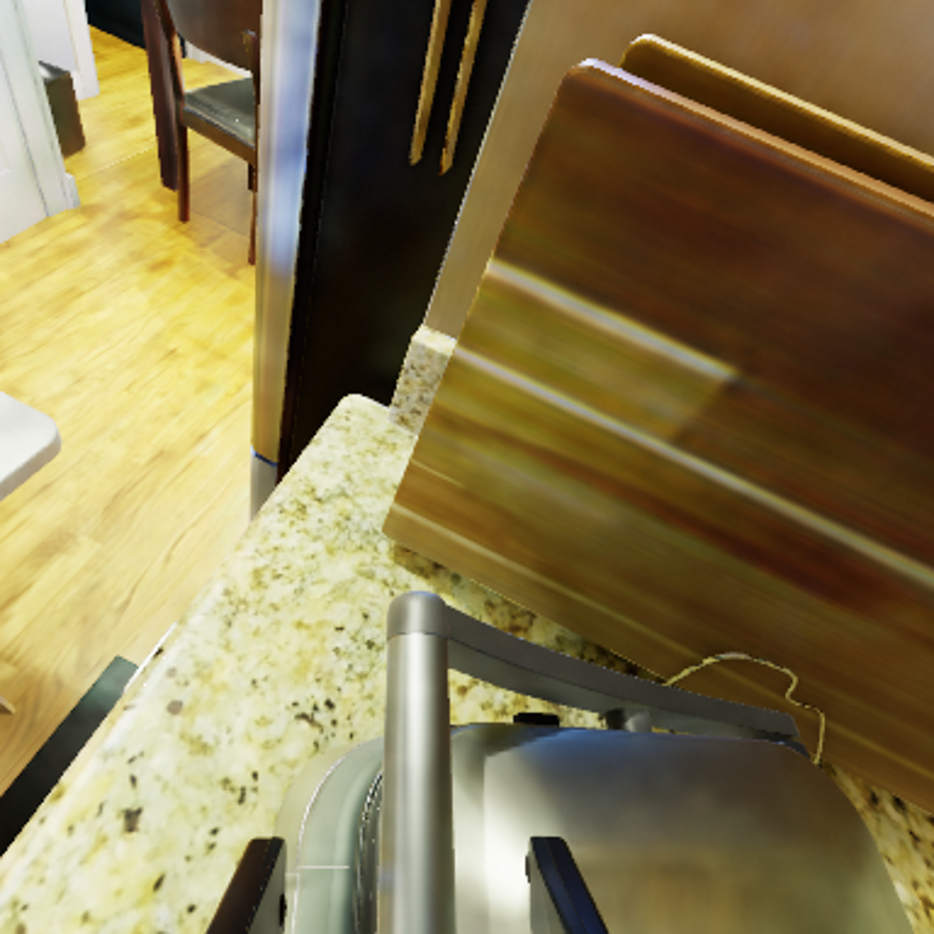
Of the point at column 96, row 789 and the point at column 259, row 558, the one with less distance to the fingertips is the point at column 96, row 789.
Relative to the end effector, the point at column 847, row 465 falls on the right.
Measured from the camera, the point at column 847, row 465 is 22.2 centimetres away.
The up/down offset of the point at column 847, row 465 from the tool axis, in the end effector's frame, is 9.3 centimetres up.
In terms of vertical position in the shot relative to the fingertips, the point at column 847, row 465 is further up.
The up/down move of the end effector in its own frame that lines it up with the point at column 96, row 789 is 7.8 centimetres down.
